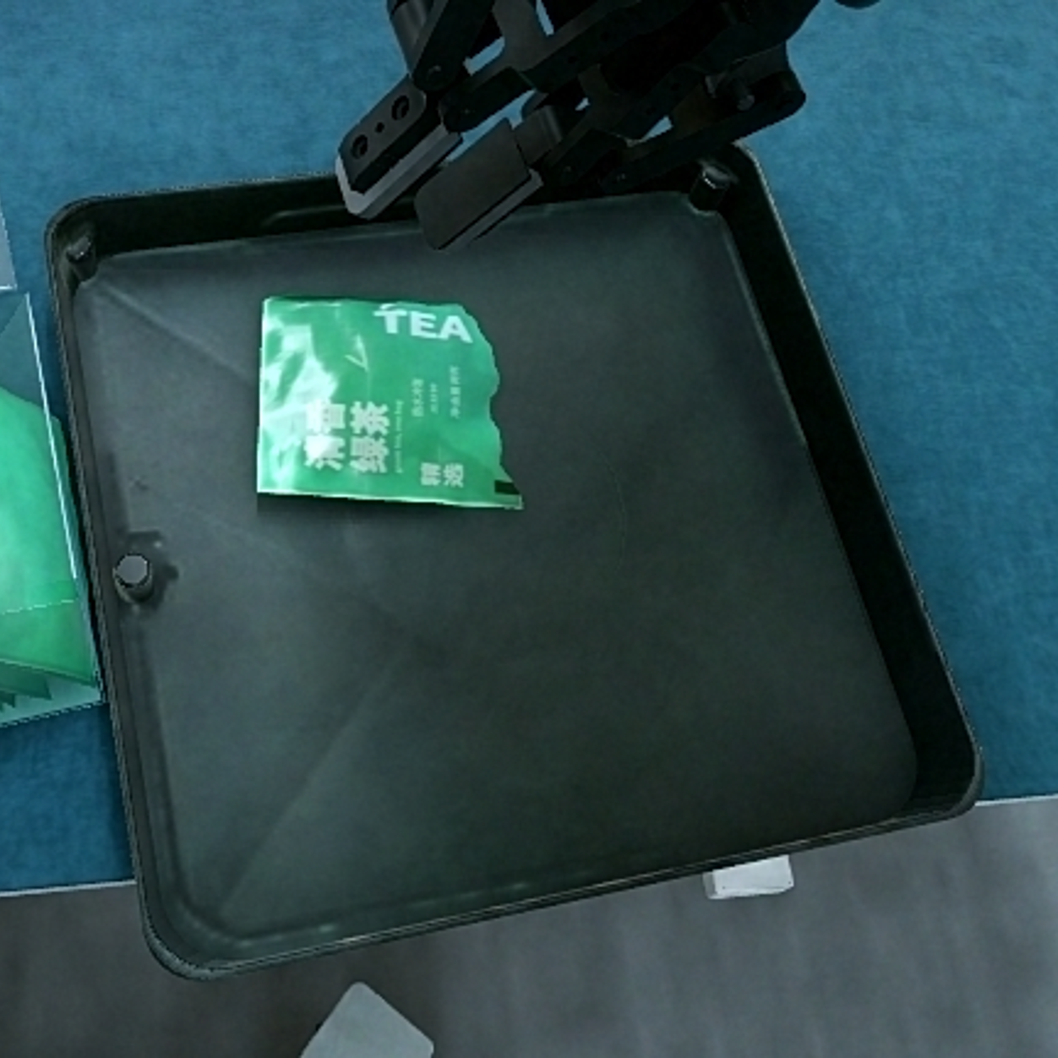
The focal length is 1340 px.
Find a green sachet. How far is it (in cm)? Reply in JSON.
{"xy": [368, 380], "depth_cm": 48.6}
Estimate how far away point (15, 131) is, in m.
0.535
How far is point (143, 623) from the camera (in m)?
0.447
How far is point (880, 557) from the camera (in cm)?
46.5
